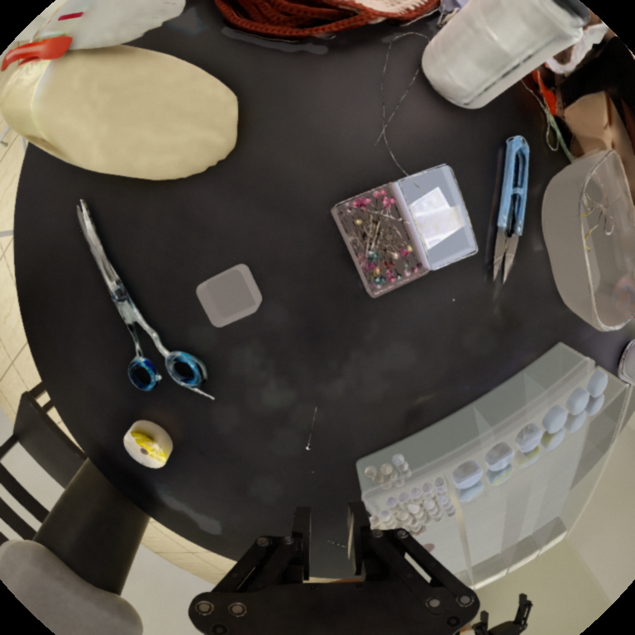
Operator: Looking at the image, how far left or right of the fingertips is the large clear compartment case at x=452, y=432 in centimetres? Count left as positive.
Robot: -10
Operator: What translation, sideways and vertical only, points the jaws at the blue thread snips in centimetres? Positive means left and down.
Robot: (-13, -16)
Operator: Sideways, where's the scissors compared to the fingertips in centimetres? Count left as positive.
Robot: 14
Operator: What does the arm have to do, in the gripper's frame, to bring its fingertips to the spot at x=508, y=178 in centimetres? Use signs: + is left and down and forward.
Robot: (-12, -19, 2)
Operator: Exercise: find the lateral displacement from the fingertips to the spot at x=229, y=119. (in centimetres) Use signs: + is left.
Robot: 5
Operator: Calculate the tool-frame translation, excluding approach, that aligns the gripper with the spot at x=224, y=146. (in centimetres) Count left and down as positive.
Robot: (6, -19)
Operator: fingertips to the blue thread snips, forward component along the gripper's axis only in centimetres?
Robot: 3
